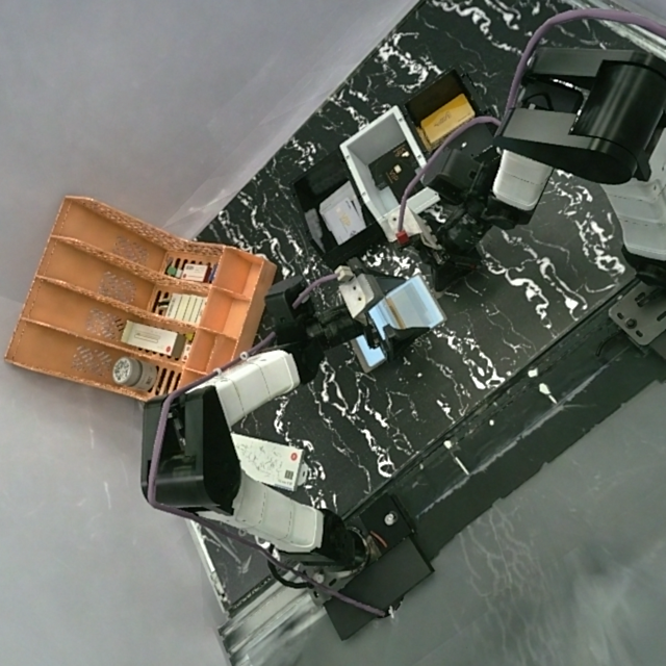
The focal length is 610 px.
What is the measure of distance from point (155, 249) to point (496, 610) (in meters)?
0.985

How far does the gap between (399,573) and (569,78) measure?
0.690m

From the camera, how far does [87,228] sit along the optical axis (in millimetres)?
1214

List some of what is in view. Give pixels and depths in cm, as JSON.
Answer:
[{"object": "orange organizer", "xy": [65, 322], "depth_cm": 120.7}, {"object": "gold card", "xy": [432, 125], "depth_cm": 108.3}, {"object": "black bin", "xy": [439, 86], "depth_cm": 104.3}]

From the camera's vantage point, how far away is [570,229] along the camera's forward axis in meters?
0.925

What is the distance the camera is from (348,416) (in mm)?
1036

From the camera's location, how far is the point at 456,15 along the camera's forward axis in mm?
1148

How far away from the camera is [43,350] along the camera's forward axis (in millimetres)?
1180

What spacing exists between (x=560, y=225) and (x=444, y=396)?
1.040 feet

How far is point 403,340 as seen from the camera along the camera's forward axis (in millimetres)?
946

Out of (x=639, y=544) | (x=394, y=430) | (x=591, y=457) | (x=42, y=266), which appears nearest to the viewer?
(x=639, y=544)

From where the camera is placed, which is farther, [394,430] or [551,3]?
[551,3]

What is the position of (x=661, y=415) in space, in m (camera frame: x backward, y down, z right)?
(-0.797, 0.108, 0.428)

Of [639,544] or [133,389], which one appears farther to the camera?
[133,389]

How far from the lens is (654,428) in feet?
2.616

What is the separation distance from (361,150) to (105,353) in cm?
67.7

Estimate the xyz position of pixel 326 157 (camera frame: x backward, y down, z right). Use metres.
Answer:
(-1.112, -0.319, -0.012)

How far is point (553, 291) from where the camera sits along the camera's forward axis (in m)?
0.913
